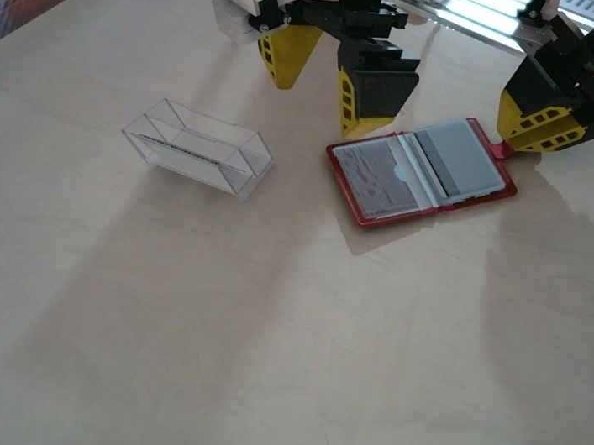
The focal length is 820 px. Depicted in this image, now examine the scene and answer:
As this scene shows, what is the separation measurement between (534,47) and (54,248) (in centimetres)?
46.4

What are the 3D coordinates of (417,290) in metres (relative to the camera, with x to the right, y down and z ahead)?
(0.097, 0.055, 0.661)

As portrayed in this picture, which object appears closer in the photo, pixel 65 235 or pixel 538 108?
pixel 538 108

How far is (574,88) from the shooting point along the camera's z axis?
66.0 cm

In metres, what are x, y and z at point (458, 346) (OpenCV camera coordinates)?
(0.123, 0.094, 0.625)

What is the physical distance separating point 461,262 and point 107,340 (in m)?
0.292

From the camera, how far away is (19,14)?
1016 mm

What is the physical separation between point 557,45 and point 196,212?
33.6 centimetres

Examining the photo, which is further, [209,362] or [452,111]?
[452,111]

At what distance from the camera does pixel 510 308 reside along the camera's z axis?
644mm

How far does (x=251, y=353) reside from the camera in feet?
2.077

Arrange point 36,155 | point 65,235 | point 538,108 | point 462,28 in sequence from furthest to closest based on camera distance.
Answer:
point 462,28, point 36,155, point 65,235, point 538,108

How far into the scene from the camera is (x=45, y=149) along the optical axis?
798 mm

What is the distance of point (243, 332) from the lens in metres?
0.646

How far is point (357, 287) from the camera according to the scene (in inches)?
26.26

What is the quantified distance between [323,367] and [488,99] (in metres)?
0.338

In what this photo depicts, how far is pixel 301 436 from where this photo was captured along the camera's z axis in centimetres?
58.6
